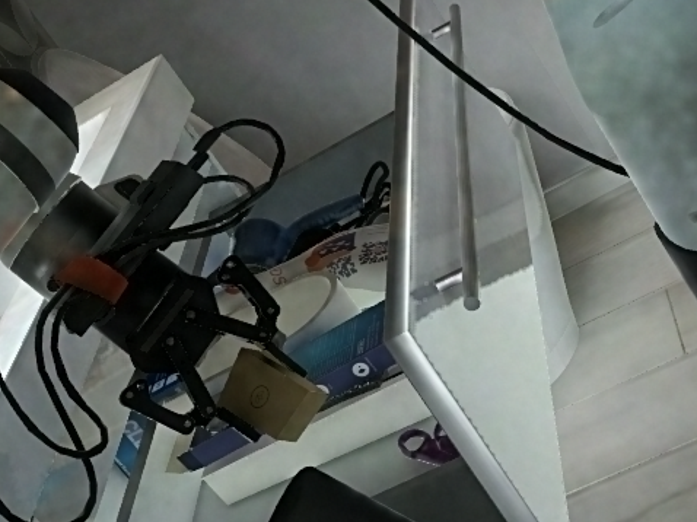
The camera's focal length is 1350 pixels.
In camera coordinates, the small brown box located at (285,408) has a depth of 100.0 centimetres.
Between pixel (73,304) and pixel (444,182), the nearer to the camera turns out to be pixel (73,304).
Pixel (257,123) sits 95.3 centimetres from the camera.
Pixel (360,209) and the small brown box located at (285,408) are 54.1 centimetres apart.
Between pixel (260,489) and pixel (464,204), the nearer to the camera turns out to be pixel (464,204).
